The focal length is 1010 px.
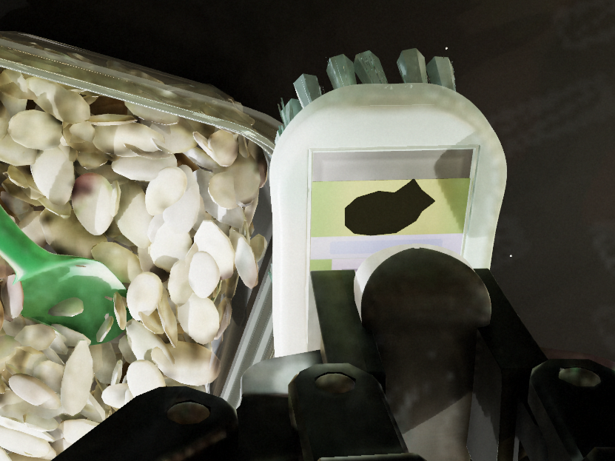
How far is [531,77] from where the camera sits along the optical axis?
0.338 meters

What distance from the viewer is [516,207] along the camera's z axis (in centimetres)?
36.4

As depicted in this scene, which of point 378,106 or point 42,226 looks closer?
point 378,106

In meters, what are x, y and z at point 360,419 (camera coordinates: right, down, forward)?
(0.006, 0.022, 0.117)

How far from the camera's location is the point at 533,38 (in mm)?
331

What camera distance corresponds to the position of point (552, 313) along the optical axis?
15.27 inches

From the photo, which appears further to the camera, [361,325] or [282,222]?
[282,222]

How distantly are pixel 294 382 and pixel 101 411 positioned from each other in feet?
0.773

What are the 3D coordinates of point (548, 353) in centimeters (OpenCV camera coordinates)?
(3.4, 1.8, 14.7)

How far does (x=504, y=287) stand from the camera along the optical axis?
1.250 ft

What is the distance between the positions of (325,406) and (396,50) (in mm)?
228

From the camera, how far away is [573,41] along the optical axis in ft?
1.090

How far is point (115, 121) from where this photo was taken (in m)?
0.297

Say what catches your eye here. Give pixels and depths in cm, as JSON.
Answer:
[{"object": "seed", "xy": [45, 399], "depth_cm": 33.3}]

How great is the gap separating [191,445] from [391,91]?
78mm

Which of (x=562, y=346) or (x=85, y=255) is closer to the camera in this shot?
(x=85, y=255)

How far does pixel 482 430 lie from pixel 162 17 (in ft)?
0.701

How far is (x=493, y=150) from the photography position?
17.2cm
